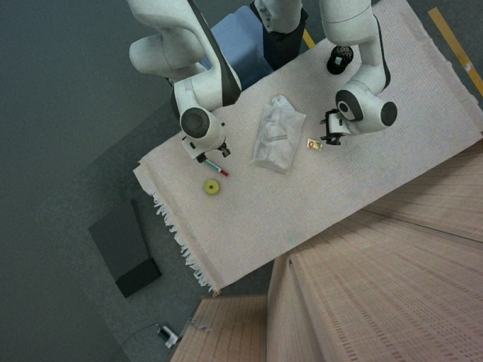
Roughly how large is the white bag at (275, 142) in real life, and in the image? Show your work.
True span ≈ 27.0 cm
Edge pixels: (269, 168), (285, 108)
Span in the image = √((285 − 269)² + (168 − 108)²) = 62 px
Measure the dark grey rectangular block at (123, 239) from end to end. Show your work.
True span ≈ 45.2 cm
Edge pixels: (109, 212), (137, 266)
Span in the image = √((137 − 109)² + (266 − 212)²) = 61 px
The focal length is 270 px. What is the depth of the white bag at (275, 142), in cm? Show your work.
Depth = focal length × true span / span in the image = 270 × 27.0 / 62 = 117.6 cm
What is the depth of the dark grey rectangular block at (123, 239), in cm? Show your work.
Depth = focal length × true span / span in the image = 270 × 45.2 / 61 = 200.1 cm
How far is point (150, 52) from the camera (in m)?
0.861
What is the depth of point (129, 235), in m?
2.018
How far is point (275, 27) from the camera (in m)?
1.173
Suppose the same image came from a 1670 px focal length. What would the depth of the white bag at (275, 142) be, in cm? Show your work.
Depth = focal length × true span / span in the image = 1670 × 27.0 / 62 = 727.3 cm
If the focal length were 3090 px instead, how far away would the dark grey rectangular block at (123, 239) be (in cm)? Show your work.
Depth = focal length × true span / span in the image = 3090 × 45.2 / 61 = 2289.6 cm
